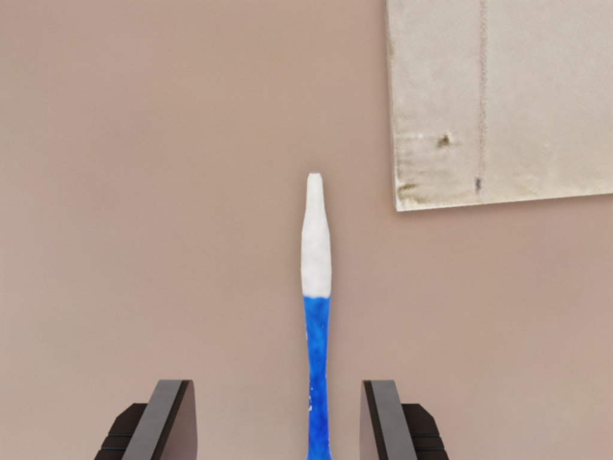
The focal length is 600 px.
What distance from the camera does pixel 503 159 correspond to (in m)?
0.17

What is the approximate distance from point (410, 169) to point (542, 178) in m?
0.04

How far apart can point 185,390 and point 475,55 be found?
0.376ft

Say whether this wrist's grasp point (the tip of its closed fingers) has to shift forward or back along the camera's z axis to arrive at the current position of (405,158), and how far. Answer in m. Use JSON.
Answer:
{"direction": "forward", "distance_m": 0.044}

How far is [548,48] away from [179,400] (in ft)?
0.43

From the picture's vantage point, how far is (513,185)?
0.575 feet

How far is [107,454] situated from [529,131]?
13.6 centimetres

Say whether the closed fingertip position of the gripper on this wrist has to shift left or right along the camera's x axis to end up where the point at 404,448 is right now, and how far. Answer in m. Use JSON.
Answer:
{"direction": "right", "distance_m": 0.024}

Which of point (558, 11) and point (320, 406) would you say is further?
point (320, 406)

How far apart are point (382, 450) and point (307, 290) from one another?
83 millimetres

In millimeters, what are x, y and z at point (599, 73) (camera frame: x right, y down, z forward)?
(81, -43, 165)

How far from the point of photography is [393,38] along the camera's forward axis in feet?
0.53

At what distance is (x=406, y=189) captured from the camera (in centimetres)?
17.6

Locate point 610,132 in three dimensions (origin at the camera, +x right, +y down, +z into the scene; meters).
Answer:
(0.086, -0.028, 0.170)

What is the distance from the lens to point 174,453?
0.375 ft

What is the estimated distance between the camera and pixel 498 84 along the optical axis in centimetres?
16.6

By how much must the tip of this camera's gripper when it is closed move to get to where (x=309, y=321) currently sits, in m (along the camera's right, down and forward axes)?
(0.007, -0.014, 0.060)

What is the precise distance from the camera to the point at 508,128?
0.17m

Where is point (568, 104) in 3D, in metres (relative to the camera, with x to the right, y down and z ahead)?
(0.073, -0.035, 0.168)

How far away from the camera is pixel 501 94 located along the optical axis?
0.17 metres

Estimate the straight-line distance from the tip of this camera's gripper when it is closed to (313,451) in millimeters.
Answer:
82

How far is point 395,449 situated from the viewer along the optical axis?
106mm

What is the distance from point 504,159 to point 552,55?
0.100 feet

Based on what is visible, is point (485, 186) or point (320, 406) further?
point (320, 406)

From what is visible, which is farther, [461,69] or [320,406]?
[320,406]
